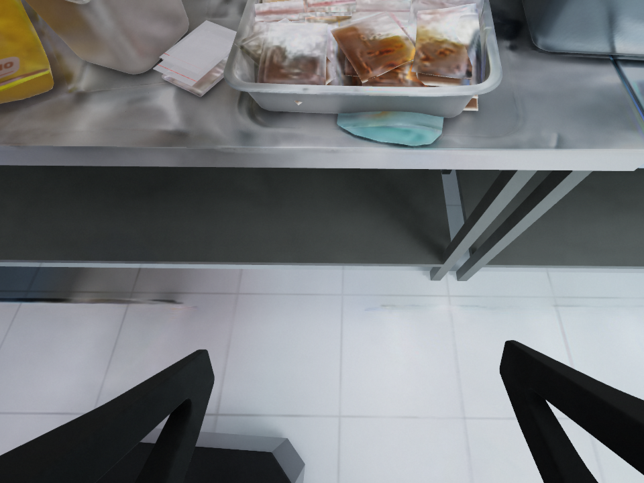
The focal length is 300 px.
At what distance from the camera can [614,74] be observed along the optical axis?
38.7cm

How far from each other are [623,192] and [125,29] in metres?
1.512

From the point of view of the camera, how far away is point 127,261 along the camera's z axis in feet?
3.607

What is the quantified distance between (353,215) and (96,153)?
30.98 inches

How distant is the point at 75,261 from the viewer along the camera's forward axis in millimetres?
1117

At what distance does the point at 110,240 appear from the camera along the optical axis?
1.133 meters

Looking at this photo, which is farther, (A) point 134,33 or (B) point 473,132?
(A) point 134,33

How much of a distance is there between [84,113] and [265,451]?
772 mm

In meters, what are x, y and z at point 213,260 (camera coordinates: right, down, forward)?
(-0.354, 0.062, 1.064)

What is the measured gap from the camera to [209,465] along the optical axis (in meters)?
0.754

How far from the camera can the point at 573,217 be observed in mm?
1005

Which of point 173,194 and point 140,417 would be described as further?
point 173,194

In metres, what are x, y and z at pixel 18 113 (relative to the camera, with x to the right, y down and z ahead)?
(-0.391, -0.168, 0.438)

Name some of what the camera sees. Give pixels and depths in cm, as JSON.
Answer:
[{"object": "small clear zip bag", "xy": [203, 51], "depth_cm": 44.8}, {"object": "filled sauce sachet", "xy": [443, 58], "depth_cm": 32.7}, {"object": "tray", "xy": [440, 104], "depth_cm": 34.9}, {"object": "light teal cloth", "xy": [412, 123], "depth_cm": 36.2}]

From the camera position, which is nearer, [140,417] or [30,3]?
[140,417]

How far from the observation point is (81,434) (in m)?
0.062

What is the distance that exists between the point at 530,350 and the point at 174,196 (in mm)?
1272

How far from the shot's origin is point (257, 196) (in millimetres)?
1158
